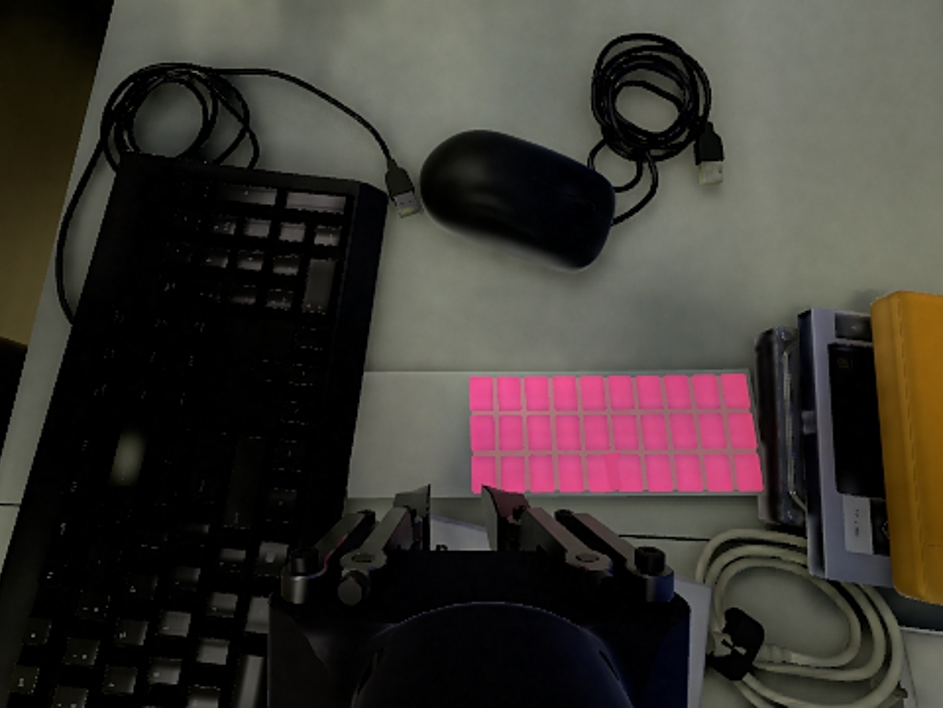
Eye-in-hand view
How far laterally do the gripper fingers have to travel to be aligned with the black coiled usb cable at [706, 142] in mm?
Right: 151 mm.
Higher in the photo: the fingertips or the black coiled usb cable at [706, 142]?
The black coiled usb cable at [706, 142].
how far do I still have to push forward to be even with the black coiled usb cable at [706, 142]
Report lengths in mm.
76 mm.
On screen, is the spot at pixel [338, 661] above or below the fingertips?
Below.
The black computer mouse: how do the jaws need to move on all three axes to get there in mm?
Right: 38 mm; up: 139 mm; forward: 41 mm.
